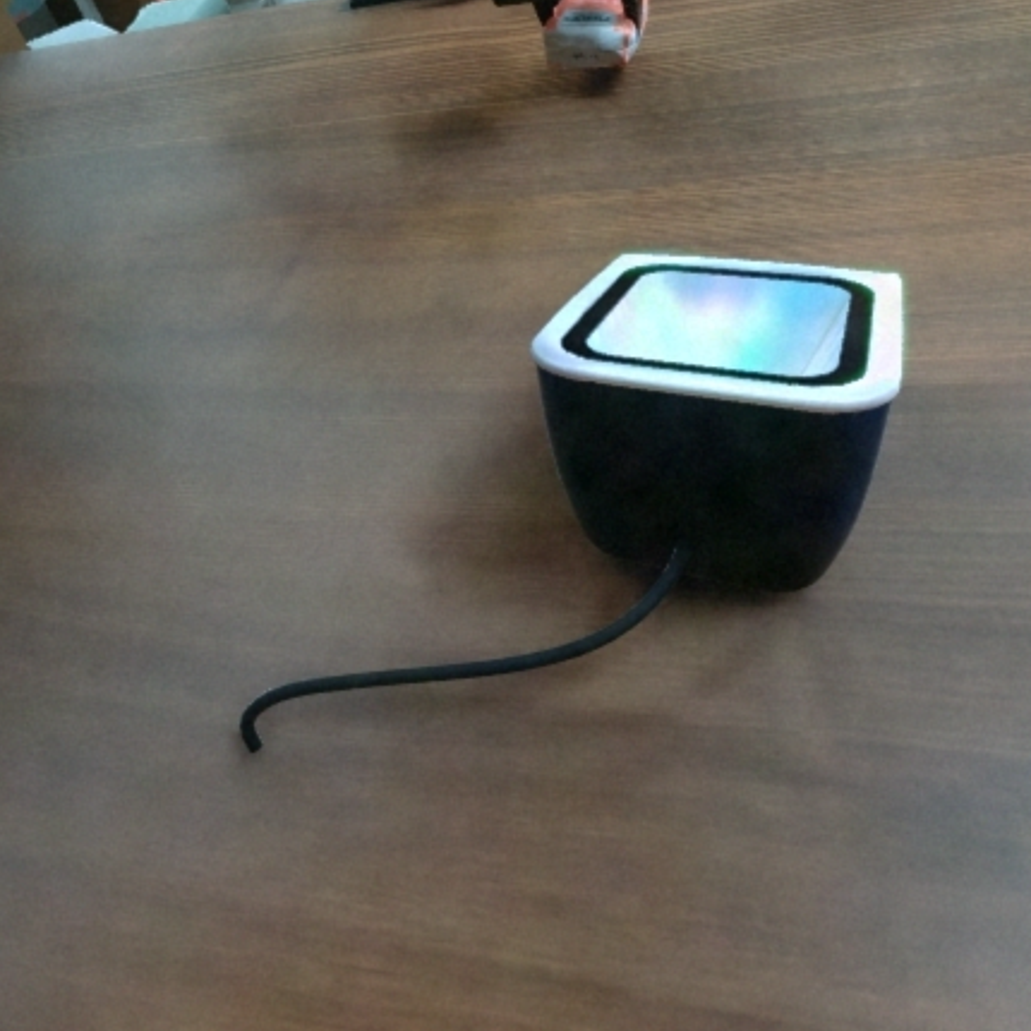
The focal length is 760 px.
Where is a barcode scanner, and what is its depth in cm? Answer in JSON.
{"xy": [703, 351], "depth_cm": 24.4}
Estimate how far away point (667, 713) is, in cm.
21.5
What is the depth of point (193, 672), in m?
0.26
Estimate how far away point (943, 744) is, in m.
0.20
